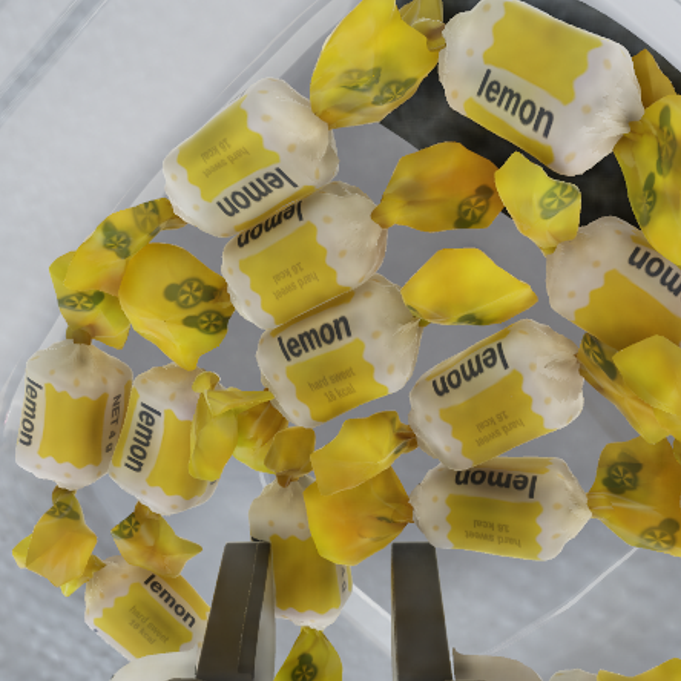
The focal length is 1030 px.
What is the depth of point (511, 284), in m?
0.133
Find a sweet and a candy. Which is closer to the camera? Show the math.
Sweet: pixel (273, 519), depth ≈ 15.6 cm
Candy: pixel (551, 97), depth ≈ 12.1 cm
Depths: 12.1 < 15.6
Answer: candy
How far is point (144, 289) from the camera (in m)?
0.150
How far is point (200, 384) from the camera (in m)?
0.154
